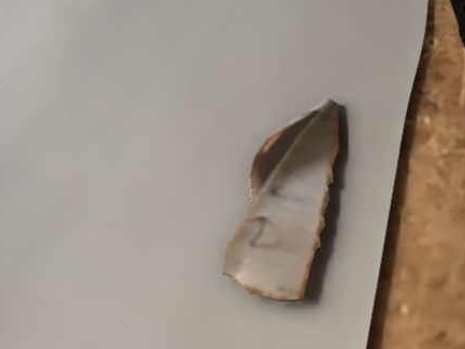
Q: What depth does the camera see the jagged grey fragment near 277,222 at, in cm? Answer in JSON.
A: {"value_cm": 28.4}
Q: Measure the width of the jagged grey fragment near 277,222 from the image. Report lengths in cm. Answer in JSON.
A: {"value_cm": 3.4}
